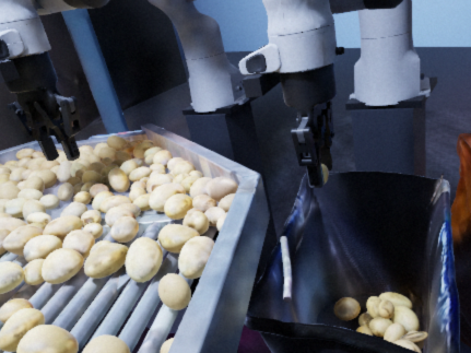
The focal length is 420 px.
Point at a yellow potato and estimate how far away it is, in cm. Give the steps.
Location: (172, 210)
Opposite edges: (168, 216), (188, 195)
Size in pixels = √((188 − 168)² + (216 − 195)²) = 29 px
Actual size ≈ 4.5 cm
Distance from the camera = focal length × actual size ÷ size in pixels = 420 × 4.5 ÷ 29 = 65.2 cm
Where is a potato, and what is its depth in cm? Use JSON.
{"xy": [413, 321], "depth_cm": 75.3}
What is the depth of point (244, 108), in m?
1.24
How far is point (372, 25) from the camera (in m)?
0.88
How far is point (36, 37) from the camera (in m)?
0.62
